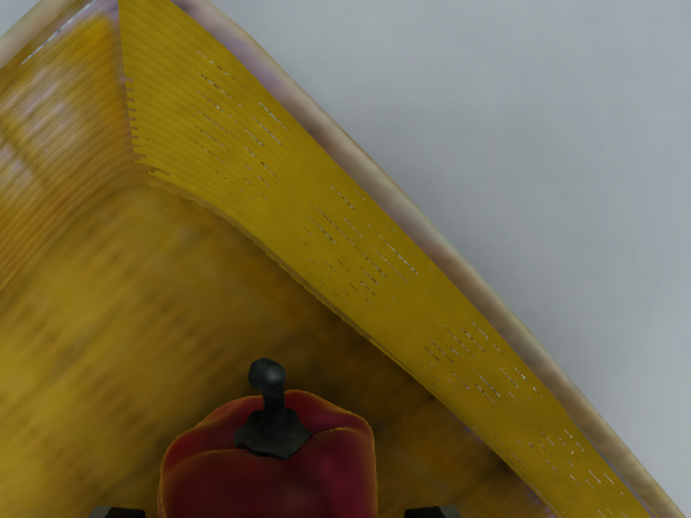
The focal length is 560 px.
[request] between the spot at (538, 332) and the spot at (133, 398) which is further from camera
[reply] the spot at (538, 332)
[request] between the spot at (349, 419) and the spot at (193, 367) which is further from camera
[reply] the spot at (193, 367)
[request] Is the gap between the camera and the spot at (54, 468) smaller than 10 centimeters?
[reply] no
[request] I need to know: is the spot at (301, 263) over 40 centimeters from the camera?
[reply] no
[request] What's the z-distance of the spot at (118, 361) from the camera, in cm?
[reply] around 17.6 centimeters
